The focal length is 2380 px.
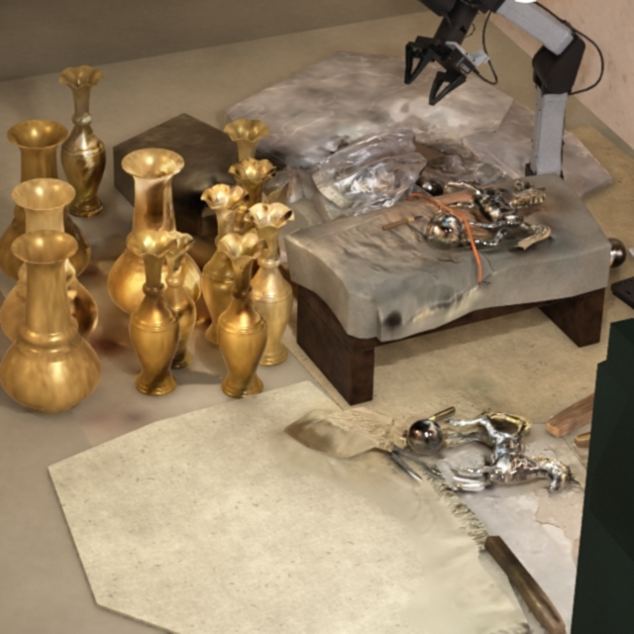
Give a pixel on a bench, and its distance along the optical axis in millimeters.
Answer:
(353, 374), 4442 millimeters

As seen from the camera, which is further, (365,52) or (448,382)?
(365,52)

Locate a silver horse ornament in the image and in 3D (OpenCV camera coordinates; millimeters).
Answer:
[504, 203], at (359, -217, 4552)

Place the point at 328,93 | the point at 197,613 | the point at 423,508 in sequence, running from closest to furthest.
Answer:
the point at 197,613
the point at 423,508
the point at 328,93

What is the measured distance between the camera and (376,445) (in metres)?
4.329

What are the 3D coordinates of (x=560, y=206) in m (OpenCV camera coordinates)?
(0.473, -0.215, 4.638)

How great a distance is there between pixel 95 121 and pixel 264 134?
80.0 cm

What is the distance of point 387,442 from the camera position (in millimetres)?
4328

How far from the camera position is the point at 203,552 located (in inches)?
161.06

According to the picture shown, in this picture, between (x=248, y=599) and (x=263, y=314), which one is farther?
(x=263, y=314)

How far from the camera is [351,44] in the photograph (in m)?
5.802

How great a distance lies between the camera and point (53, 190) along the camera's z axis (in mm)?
4525

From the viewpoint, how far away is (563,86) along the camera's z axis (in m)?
4.805

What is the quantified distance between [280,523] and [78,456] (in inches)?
16.33

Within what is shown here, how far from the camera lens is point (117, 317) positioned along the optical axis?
4.734 m

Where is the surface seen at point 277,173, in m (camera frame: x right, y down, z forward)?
(-0.083, -0.302, 5.033)

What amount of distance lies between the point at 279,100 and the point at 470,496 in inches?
55.22

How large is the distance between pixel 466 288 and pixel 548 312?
1.147 ft

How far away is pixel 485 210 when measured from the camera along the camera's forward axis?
4.550m
